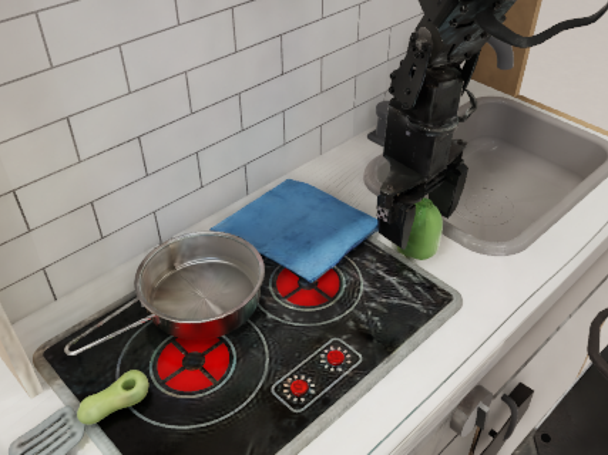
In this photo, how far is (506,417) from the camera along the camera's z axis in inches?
25.33

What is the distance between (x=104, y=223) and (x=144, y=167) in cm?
5.5

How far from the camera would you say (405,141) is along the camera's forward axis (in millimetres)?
484

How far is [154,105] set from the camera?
480 millimetres

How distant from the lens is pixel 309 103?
604 millimetres

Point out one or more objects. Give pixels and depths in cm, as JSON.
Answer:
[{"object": "blue cloth", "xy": [279, 222], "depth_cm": 56.0}, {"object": "spatula", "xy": [124, 393], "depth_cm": 42.0}, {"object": "silver metal pot", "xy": [184, 285], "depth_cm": 51.0}]

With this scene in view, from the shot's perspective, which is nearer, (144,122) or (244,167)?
(144,122)

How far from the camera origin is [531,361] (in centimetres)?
59.9

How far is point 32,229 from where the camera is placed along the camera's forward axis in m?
0.458

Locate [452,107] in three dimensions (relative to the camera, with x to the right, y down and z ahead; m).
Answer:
(0.108, -0.088, 0.455)

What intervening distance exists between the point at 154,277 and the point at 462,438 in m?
0.297

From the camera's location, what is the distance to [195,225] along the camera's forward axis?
1.881 ft

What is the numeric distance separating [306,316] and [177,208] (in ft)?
0.507

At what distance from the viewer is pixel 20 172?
430 mm

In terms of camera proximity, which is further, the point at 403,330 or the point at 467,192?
the point at 467,192

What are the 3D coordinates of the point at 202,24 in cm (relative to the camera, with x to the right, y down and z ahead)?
(-7.6, -15.2, 47.4)

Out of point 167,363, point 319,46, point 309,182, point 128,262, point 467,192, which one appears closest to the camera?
point 167,363

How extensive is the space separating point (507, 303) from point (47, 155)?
0.362 meters
